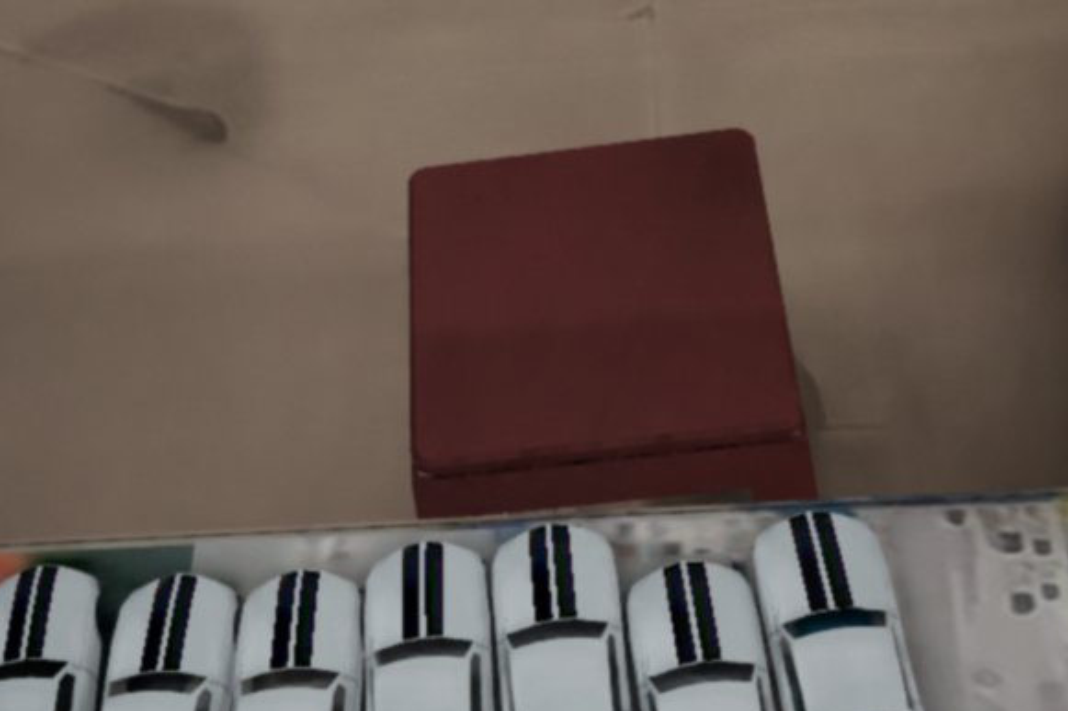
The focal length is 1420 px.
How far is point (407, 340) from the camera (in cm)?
156.7
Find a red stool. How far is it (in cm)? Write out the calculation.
Position in the image: (552, 259)
Edges: (410, 332), (784, 313)
Span in the image = √((784 - 410)² + (332 - 313)²) = 374 px
Real span ≈ 26.8 cm
Distance = focal length × real span / span in the image = 1420 × 26.8 / 374 = 101.8 cm
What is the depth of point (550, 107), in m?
1.72
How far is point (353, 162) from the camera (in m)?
1.72
